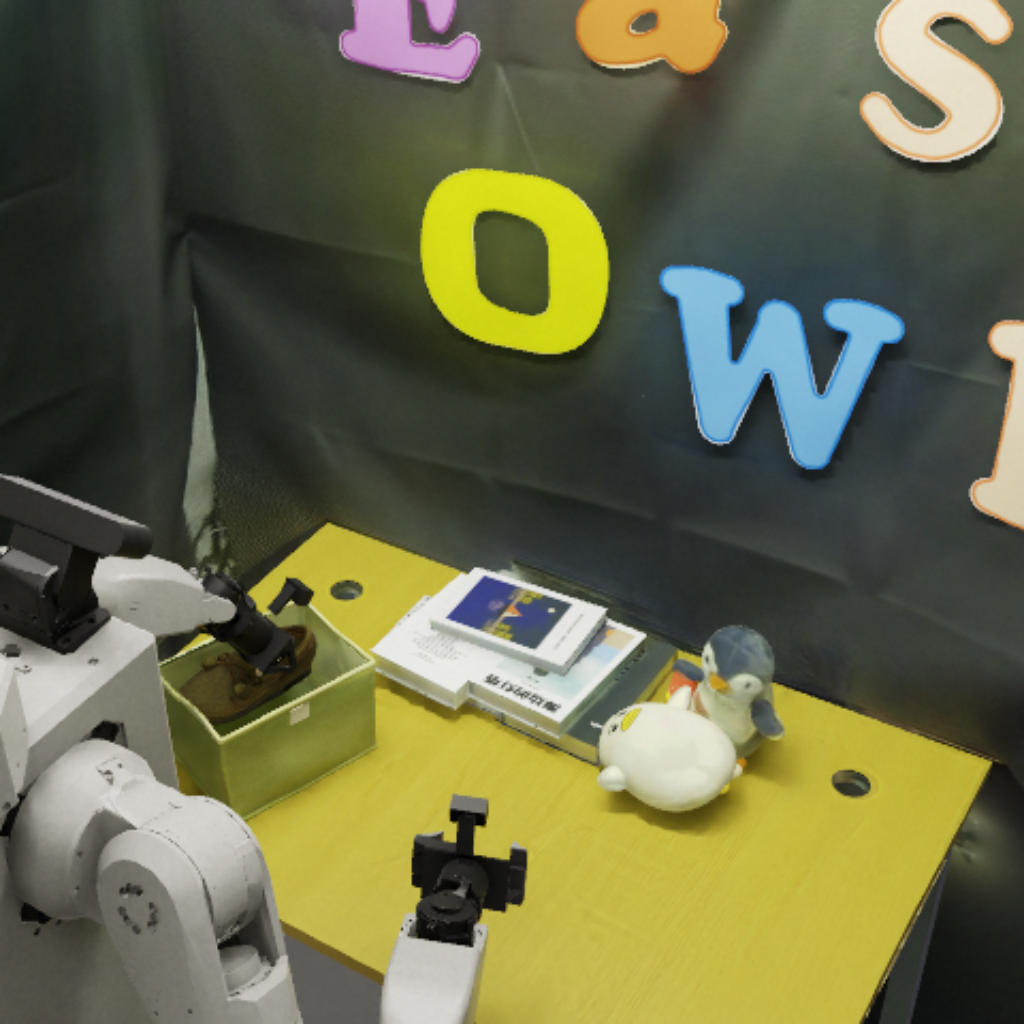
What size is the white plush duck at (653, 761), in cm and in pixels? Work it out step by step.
Actual span: about 18.6 cm
Opposite edges: (601, 788), (720, 728)
Span in the image = sqrt((720 - 601)^2 + (788 - 728)^2) = 133 px
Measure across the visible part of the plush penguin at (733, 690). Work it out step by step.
Actual span: about 15.5 cm
Opposite edges: (702, 653), (774, 740)
Span in the image = sqrt((774 - 702)^2 + (740 - 653)^2) = 113 px
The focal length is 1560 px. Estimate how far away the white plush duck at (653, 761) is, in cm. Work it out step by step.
Distance from the camera = focal length * actual span / span in the image = 1560 * 18.6 / 133 = 218.2 cm
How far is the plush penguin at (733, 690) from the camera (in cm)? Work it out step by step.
Distance from the camera = focal length * actual span / span in the image = 1560 * 15.5 / 113 = 214.0 cm
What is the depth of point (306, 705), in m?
2.217
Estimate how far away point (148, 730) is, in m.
1.426
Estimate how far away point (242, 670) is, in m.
2.291
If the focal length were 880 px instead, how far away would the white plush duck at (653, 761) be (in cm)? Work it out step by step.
Distance from the camera = focal length * actual span / span in the image = 880 * 18.6 / 133 = 123.1 cm
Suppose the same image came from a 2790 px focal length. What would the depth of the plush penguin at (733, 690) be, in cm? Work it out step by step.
Distance from the camera = focal length * actual span / span in the image = 2790 * 15.5 / 113 = 382.7 cm
